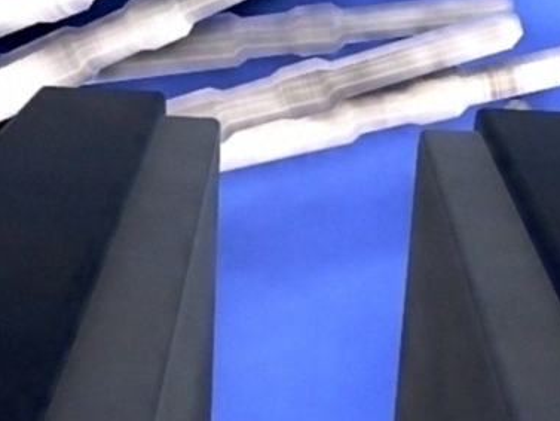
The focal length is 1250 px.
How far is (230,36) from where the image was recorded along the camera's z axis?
11.1cm

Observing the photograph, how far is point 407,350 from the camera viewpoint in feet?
0.213

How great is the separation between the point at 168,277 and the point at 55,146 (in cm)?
1.3

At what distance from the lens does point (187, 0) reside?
3.96 inches

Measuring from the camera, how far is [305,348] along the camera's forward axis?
12.6 cm

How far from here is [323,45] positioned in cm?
11.1

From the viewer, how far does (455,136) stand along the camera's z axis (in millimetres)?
63

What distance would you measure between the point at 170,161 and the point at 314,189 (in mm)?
64

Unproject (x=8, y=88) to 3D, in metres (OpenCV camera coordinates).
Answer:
(-0.022, -0.010, 0.103)

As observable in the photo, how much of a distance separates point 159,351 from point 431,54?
2.48 inches

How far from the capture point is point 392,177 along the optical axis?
12.0cm

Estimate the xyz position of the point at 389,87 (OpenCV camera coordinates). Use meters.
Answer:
(0.009, -0.010, 0.102)

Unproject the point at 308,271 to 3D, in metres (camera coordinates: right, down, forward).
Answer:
(0.003, 0.006, 0.123)

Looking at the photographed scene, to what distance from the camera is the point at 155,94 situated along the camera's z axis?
0.212ft

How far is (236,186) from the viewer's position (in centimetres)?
12.1

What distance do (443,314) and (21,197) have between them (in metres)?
0.018
